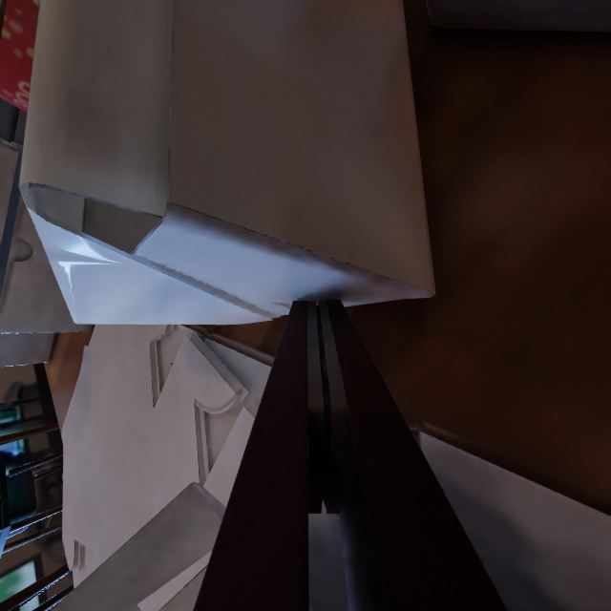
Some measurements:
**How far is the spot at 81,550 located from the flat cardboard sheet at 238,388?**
27.7 cm.

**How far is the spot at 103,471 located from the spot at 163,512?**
20.6 cm.

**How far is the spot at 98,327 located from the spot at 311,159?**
28.9 cm.

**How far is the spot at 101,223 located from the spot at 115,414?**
17.3 cm.

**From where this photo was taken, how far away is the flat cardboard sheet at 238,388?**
13.0 cm.

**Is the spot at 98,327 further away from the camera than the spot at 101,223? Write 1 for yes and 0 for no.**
1

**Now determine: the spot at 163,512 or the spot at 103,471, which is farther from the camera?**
The spot at 103,471.

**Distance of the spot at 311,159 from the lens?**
3.0 cm.

